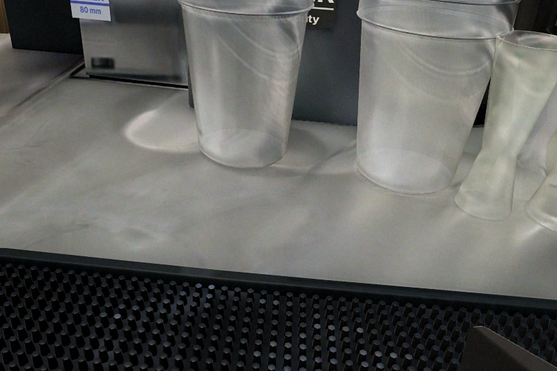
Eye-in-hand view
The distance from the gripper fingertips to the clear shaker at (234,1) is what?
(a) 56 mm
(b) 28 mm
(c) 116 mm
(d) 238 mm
d
